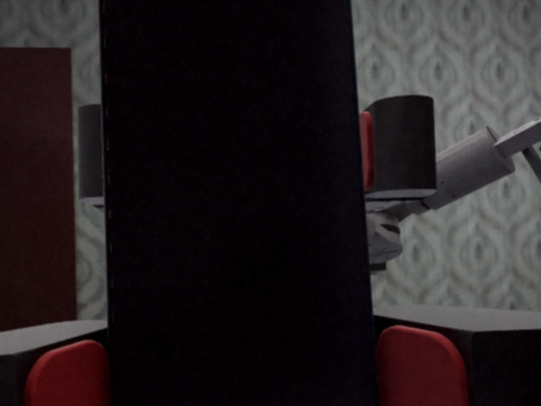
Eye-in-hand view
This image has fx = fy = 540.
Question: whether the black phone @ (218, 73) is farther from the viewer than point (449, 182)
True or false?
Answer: false

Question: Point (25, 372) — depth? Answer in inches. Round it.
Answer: 5 in

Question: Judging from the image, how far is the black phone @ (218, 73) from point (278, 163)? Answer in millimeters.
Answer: 31 mm

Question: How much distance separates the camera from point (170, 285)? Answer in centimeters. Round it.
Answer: 15 cm

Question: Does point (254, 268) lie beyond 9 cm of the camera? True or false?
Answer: true

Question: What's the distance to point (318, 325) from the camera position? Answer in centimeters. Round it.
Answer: 15 cm

